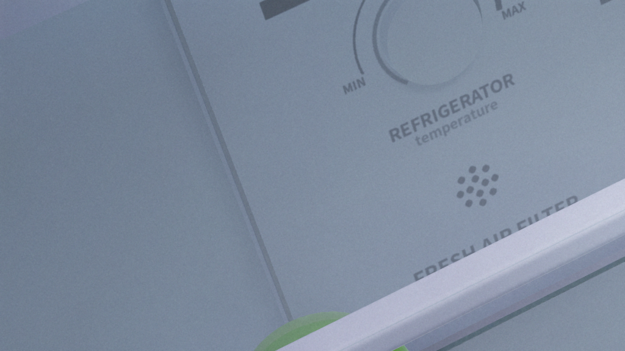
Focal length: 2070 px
Q: The spot at pixel (460, 340) is how far from the camera? Roughly is fine. Tell me briefly.
A: In this image, the depth of the spot at pixel (460, 340) is roughly 84 cm.
Q: distance from camera to the spot at pixel (484, 329)? Roughly is fine. Tell me briefly.
A: The distance from the camera to the spot at pixel (484, 329) is 84 cm.
Q: is the spot at pixel (401, 348) further away than 100 cm from cam
Reply YES or NO.
A: NO
Q: At what distance from the camera does the spot at pixel (480, 329) appear? Roughly is fine. Tell me briefly.
A: In camera coordinates, the spot at pixel (480, 329) has a depth of 84 cm.
